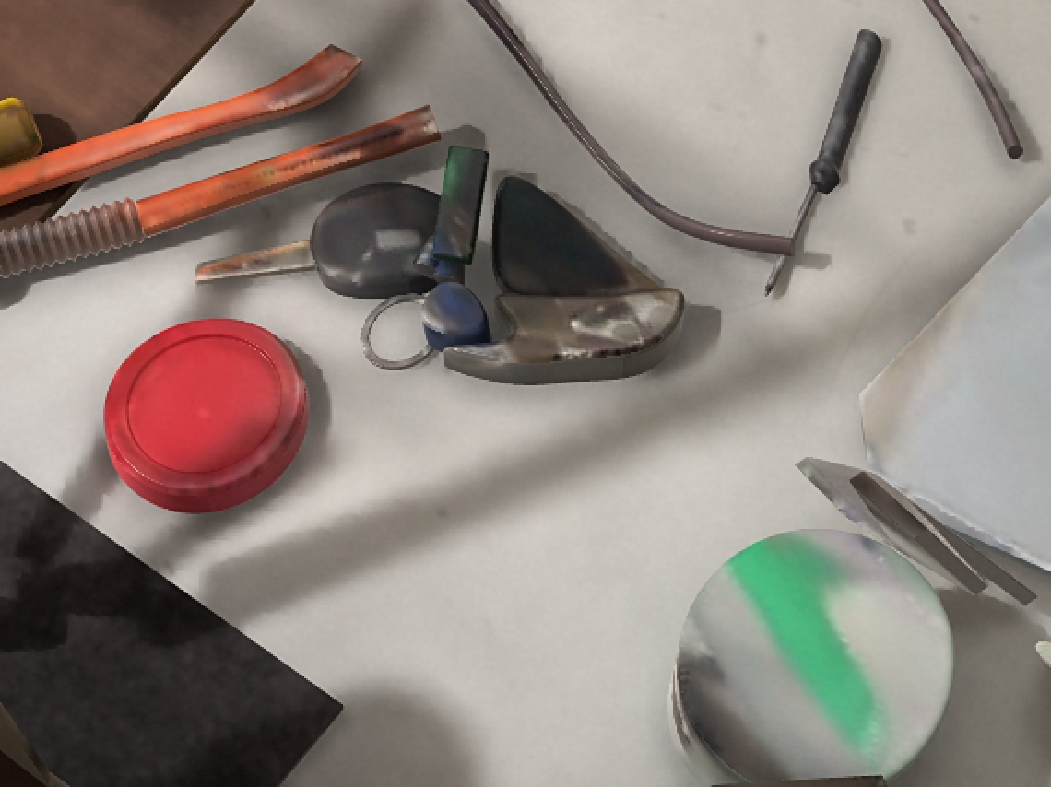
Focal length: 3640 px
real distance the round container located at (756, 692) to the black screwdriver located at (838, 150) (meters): 0.2
